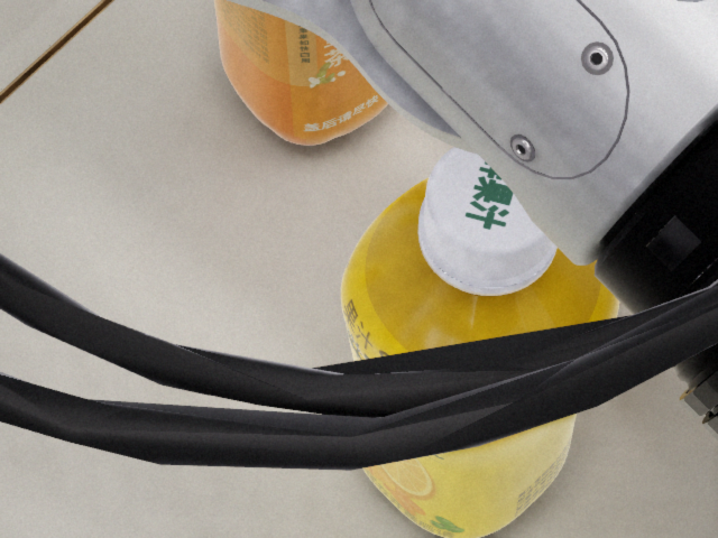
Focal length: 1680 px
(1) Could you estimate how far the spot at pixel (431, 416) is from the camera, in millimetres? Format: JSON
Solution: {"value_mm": 181}
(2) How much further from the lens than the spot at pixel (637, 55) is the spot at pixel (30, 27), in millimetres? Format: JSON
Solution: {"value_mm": 371}
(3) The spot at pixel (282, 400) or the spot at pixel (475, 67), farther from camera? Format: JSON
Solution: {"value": "spot at pixel (475, 67)"}
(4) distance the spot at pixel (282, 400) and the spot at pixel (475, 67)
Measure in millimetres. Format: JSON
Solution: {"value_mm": 56}
